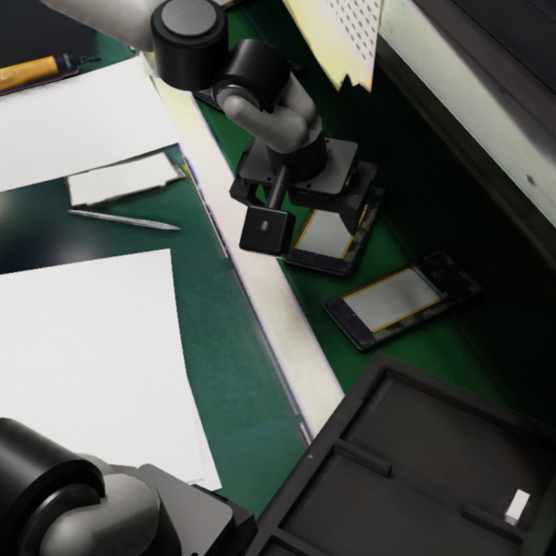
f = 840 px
Question: In terms of distance to the camera, which is greater: the spot at (x=525, y=407) or the spot at (x=479, y=101)?
[A] the spot at (x=525, y=407)
[B] the spot at (x=479, y=101)
Answer: A

Question: how much behind the spot at (x=214, y=321) is the white sheet near (x=23, y=145)
[A] 0.397 m
[B] 0.227 m
[C] 0.129 m
Answer: B

Question: Camera-to-black phone near (x=424, y=293) range?
[A] 0.883 m
[B] 0.463 m
Answer: A

Question: The spot at (x=170, y=194) vs the spot at (x=156, y=440): is the first one nearer the camera?
[A] Yes
[B] No
Answer: B

